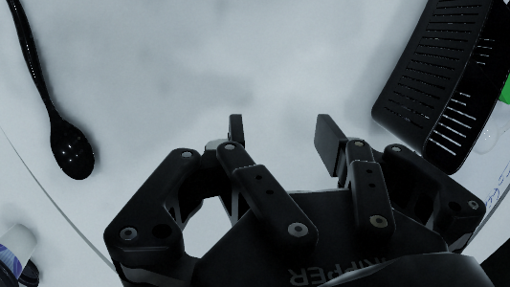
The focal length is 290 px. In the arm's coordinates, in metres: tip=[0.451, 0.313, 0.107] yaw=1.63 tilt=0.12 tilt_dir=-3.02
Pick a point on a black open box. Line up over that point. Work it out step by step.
Black open box: at (429, 56)
Going straight down, the gripper lands at: (256, 86)
Offset right in the image: about 0.169 m
Offset up in the image: about 0.046 m
Image right, in the arm's axes = (cos(yaw), sin(yaw)) = (cos(1.63), sin(1.63)) = (-0.059, 0.998)
Image up, in the arm's axes = (-sin(yaw), cos(yaw)) = (-0.998, -0.059)
Move = offset right * image right + offset up * image up = 0.169 * (-0.059, 0.998) + 0.046 * (-0.998, -0.059) = (-0.056, 0.166) m
Goal = tip + move = (0.451, 0.313) + (-0.056, 0.166) = (0.395, 0.479) m
Length of the move = sqrt((-0.056)^2 + 0.166^2) = 0.175 m
Lined up before moving (within 0.02 m)? 0.175 >= 0.02, so no
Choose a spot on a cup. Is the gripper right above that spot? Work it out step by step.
Cup: at (18, 244)
Going straight down, the gripper lands at: (256, 86)
Offset right in the image: about -0.342 m
Offset up in the image: about -0.219 m
Image right, in the arm's axes = (cos(yaw), sin(yaw)) = (cos(1.63), sin(1.63)) = (-0.059, 0.998)
Image up, in the arm's axes = (-sin(yaw), cos(yaw)) = (-0.998, -0.059)
Move = offset right * image right + offset up * image up = -0.342 * (-0.059, 0.998) + (-0.219) * (-0.998, -0.059) = (0.239, -0.328) m
Goal = tip + move = (0.451, 0.313) + (0.239, -0.328) = (0.690, -0.015) m
Length of the move = sqrt(0.239^2 + (-0.328)^2) = 0.406 m
Lined up (within 0.02 m)? 0.406 >= 0.02, so no
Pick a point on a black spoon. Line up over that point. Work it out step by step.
Black spoon: at (68, 149)
Going straight down, the gripper lands at: (256, 86)
Offset right in the image: about -0.223 m
Offset up in the image: about -0.074 m
Image right, in the arm's axes = (cos(yaw), sin(yaw)) = (cos(1.63), sin(1.63)) = (-0.059, 0.998)
Image up, in the arm's axes = (-sin(yaw), cos(yaw)) = (-0.998, -0.059)
Move = offset right * image right + offset up * image up = -0.223 * (-0.059, 0.998) + (-0.074) * (-0.998, -0.059) = (0.087, -0.218) m
Goal = tip + move = (0.451, 0.313) + (0.087, -0.218) = (0.538, 0.095) m
Length of the move = sqrt(0.087^2 + (-0.218)^2) = 0.235 m
Lined up before moving (within 0.02 m)? 0.235 >= 0.02, so no
